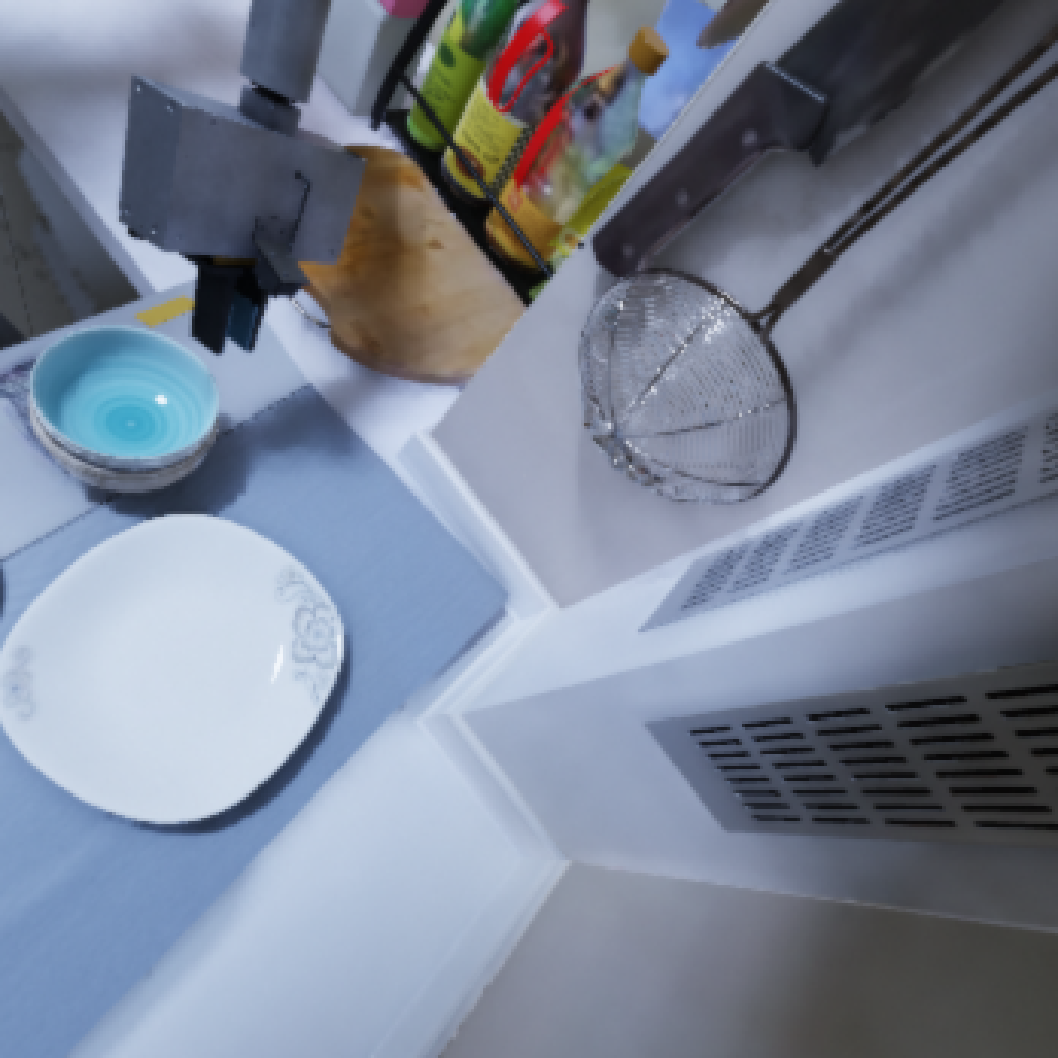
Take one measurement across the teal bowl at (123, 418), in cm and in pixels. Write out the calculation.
Physical size ~ 10.8 cm
Edges: (117, 461), (131, 328)
Apparent size = sqrt((131 - 117)**2 + (461 - 328)**2) = 134 px
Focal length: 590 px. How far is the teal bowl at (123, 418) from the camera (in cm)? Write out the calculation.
Depth = focal length * physical size / apparent size = 590 * 10.8 / 134 = 47.6 cm
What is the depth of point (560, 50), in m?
0.664
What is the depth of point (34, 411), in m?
0.431
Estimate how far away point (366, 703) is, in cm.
52.0
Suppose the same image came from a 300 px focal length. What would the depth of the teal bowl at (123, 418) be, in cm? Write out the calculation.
Depth = focal length * physical size / apparent size = 300 * 10.8 / 134 = 24.2 cm
